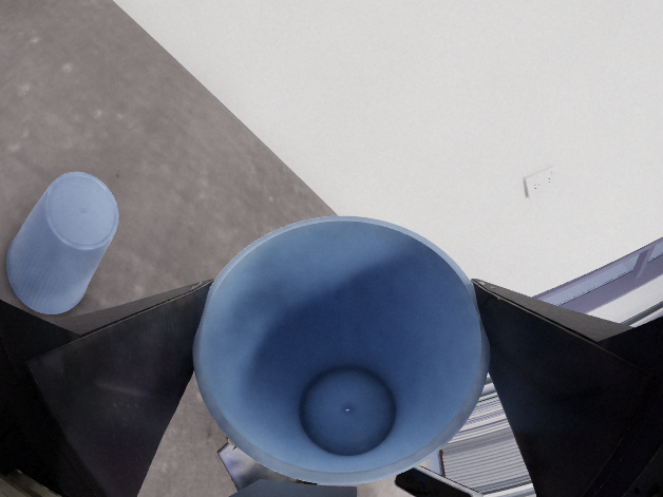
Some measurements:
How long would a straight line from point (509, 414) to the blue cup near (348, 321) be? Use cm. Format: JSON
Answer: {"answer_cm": 9.2}
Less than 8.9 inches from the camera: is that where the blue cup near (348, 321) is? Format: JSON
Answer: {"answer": true}
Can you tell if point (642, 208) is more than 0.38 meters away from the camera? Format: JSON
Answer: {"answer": true}
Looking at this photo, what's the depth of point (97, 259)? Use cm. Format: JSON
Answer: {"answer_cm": 18.5}
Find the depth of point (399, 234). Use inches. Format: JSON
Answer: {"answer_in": 4.3}
